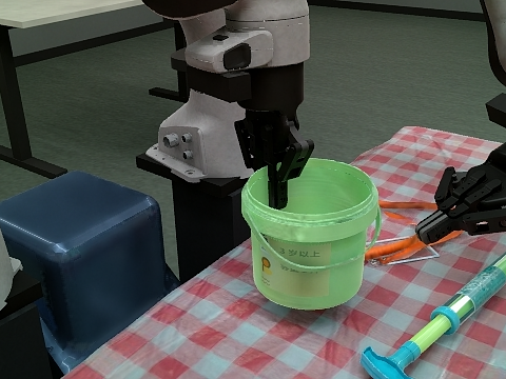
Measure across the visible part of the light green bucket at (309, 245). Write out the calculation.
True span: about 14.4 cm
Edge pixels: (251, 244), (381, 222)
Span in pixels = sqrt((381 - 251)^2 + (244 - 222)^2) = 132 px
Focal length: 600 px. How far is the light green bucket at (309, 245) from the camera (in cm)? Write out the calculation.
Distance from the camera = focal length * true span / span in pixels = 600 * 14.4 / 132 = 65.5 cm
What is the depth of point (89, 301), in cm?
83.3
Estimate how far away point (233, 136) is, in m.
0.963
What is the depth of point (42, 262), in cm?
78.8
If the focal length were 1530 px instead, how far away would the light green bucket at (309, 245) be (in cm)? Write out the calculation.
Distance from the camera = focal length * true span / span in pixels = 1530 * 14.4 / 132 = 166.9 cm
